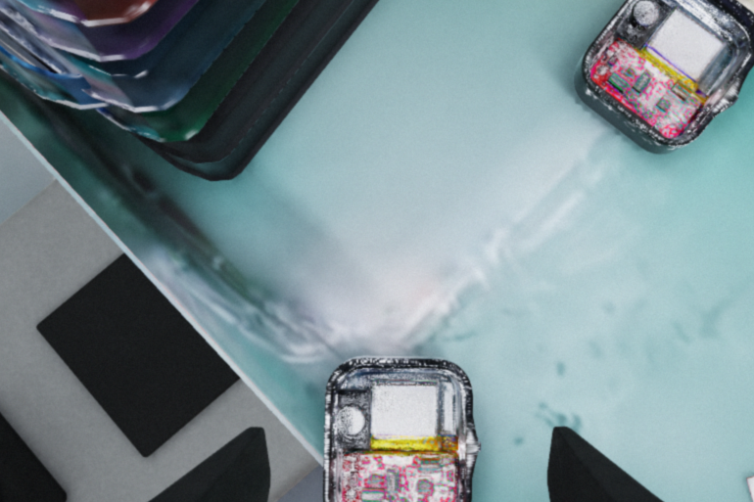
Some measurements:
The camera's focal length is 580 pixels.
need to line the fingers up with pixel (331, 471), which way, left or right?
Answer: left
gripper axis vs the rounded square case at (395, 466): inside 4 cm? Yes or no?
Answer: Yes.
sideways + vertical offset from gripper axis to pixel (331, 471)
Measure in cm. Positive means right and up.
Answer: -2.0, -2.7
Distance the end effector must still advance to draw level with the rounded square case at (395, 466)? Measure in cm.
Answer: 2.4
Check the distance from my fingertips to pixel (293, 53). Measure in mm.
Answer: 100
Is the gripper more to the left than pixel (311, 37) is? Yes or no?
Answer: No.
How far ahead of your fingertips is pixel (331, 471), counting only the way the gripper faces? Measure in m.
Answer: 0.023
